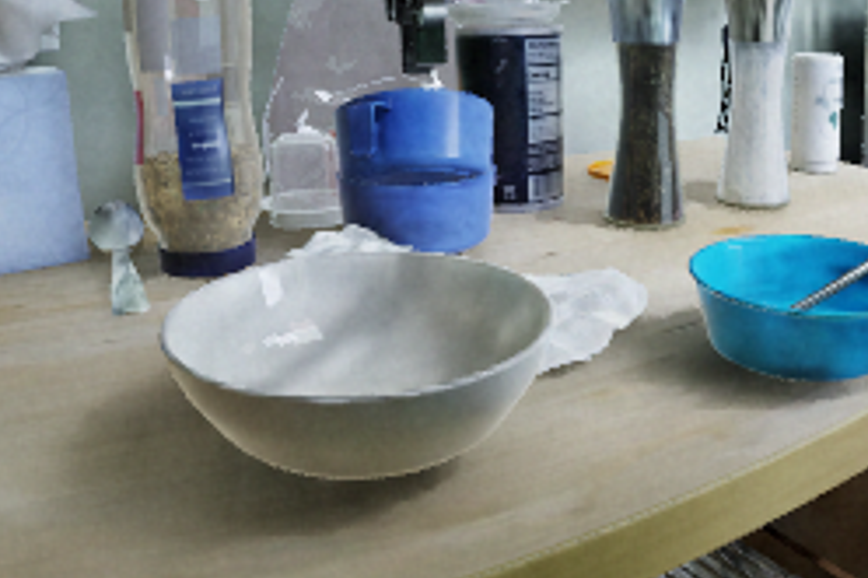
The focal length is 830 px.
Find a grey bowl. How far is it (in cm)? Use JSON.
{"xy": [348, 362], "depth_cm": 34.5}
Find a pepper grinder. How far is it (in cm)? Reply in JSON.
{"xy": [642, 22], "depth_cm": 54.1}
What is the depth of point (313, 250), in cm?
47.8
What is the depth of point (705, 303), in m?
0.347
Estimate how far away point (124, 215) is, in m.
0.599
